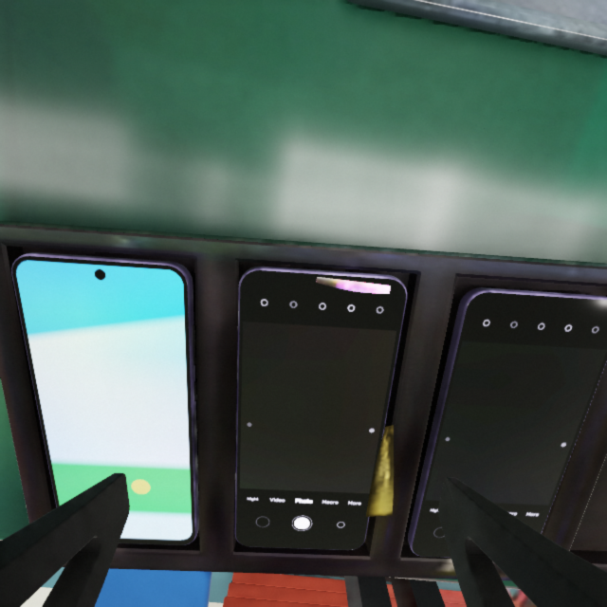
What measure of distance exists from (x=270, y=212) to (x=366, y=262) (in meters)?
0.052

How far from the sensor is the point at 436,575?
0.662 feet

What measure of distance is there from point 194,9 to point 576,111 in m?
0.171

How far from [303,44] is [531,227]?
13.5cm

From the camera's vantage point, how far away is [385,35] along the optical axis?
141 mm

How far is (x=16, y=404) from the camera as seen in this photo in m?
0.164

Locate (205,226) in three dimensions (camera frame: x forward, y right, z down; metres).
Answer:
(0.161, -0.047, -0.037)

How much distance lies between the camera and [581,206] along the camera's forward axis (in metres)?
0.162

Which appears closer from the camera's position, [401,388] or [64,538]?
[64,538]

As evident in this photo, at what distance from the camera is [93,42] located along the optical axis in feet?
0.456

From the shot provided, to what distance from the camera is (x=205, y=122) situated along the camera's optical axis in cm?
14.8

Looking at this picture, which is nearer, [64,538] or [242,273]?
[64,538]

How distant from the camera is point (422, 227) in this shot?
163 millimetres

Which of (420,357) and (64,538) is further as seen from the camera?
(420,357)

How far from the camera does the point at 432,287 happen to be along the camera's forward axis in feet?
0.498

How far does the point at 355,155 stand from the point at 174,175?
0.276ft

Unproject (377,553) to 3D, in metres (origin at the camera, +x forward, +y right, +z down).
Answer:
(0.196, 0.044, 0.147)
